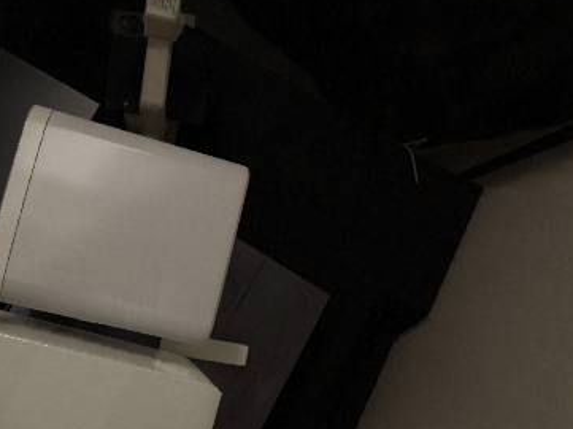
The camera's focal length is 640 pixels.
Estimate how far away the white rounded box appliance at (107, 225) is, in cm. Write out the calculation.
Actual size ≈ 29.0 cm
Edge pixels: (1, 199), (229, 256)
Size in pixels = √((229 - 1)² + (256 - 199)²) = 235 px
Distance = focal length × actual size / size in pixels = 640 × 29.0 / 235 = 79.0 cm
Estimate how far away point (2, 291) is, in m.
0.800
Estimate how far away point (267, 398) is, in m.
1.248
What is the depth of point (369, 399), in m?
1.616
